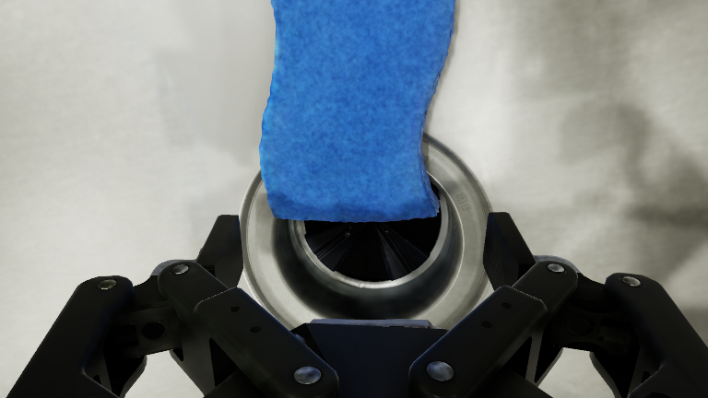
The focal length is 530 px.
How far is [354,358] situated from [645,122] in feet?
0.550

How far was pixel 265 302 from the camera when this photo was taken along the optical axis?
26.3 cm

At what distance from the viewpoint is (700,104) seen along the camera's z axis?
0.209 metres

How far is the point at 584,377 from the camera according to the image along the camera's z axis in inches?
9.83

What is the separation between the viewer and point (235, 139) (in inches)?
9.31

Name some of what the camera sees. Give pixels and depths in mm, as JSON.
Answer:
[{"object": "blue sponge", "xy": [380, 99], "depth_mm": 196}]

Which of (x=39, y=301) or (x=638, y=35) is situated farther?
(x=39, y=301)

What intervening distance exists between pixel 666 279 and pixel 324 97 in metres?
0.169

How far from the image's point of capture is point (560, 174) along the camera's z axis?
22.6 cm

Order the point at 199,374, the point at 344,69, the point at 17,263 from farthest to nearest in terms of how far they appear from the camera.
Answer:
the point at 17,263, the point at 344,69, the point at 199,374

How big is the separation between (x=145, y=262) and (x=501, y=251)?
6.88 inches

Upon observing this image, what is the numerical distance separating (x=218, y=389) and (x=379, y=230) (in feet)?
0.643

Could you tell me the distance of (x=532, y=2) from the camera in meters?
0.204

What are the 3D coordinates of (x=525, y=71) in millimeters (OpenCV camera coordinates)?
(69, -52, 213)

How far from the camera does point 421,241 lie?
296 mm

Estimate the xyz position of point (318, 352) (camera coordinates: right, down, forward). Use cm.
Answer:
(-0.8, 3.4, 11.8)

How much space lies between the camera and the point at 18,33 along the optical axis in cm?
22.4

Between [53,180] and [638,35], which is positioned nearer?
[638,35]
